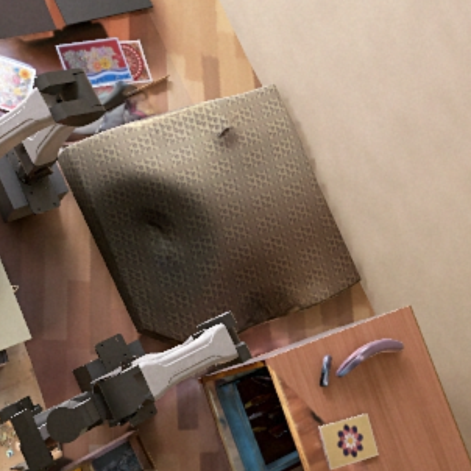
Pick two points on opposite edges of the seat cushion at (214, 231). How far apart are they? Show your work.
Actual span ≈ 59.7 cm
Opposite edges: (163, 113), (255, 325)
Span in the image = √((255 − 163)² + (325 − 113)²) = 231 px
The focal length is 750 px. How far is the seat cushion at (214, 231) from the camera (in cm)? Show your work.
Depth = focal length × actual span / span in the image = 750 × 59.7 / 231 = 193.8 cm
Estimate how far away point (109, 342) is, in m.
1.676
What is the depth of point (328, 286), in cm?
206.2
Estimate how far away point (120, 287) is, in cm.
181.8
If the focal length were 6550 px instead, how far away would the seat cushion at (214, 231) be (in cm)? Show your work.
Depth = focal length × actual span / span in the image = 6550 × 59.7 / 231 = 1692.8 cm
